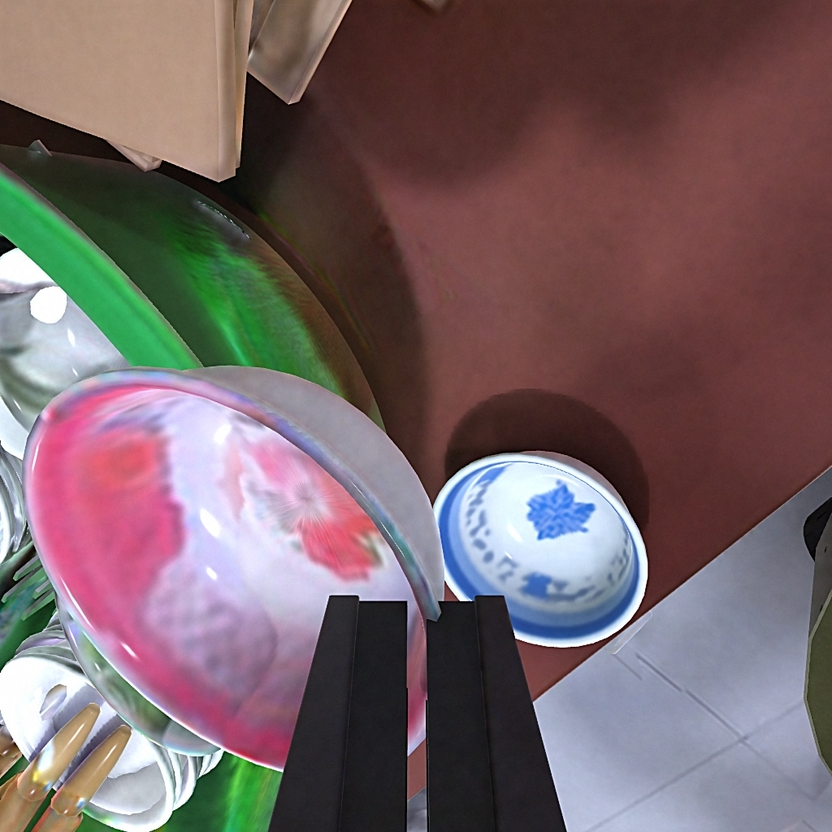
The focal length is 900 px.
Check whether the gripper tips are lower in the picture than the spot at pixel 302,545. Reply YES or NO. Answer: YES.
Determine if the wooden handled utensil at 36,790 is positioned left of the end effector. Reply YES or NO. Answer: YES
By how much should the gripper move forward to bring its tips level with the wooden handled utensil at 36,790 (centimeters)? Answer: The axial distance from the jaws to the wooden handled utensil at 36,790 is 15.1 centimeters.
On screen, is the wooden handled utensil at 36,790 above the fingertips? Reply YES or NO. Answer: NO.
